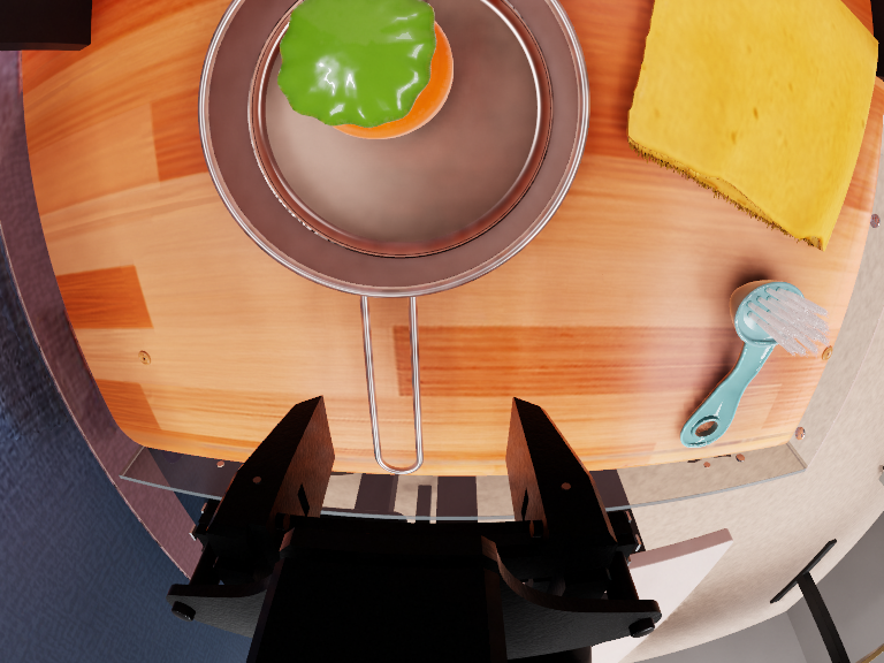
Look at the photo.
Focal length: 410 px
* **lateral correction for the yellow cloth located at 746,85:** right
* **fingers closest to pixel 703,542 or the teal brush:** the teal brush
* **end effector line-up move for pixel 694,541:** right: 18.8 cm, down: 15.3 cm
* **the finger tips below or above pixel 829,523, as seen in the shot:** above
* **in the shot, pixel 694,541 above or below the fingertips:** below
